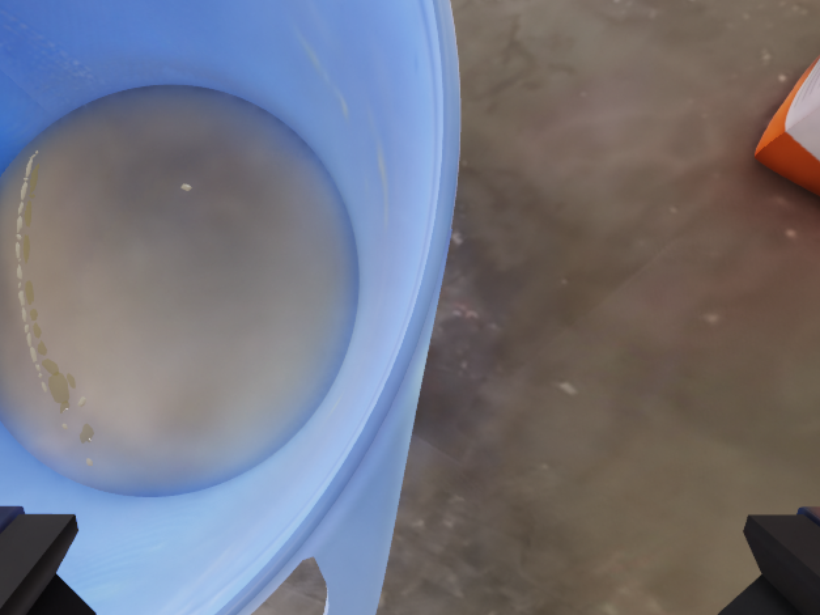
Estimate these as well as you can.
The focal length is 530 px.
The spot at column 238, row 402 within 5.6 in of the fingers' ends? No.
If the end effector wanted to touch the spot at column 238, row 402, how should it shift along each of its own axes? The TCP reaches the spot at column 238, row 402 after a tool-frame translation of 2.7 in to the left, 2.6 in down and 7.2 in forward.
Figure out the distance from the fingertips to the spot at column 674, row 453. Roughly 9.7 in.
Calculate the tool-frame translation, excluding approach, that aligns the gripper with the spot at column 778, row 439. It's 8.4 in to the right and 3.0 in down in the gripper's frame.
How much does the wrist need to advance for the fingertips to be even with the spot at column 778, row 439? Roughly 6.4 in.
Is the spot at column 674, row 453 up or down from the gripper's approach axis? It's down in the gripper's frame.
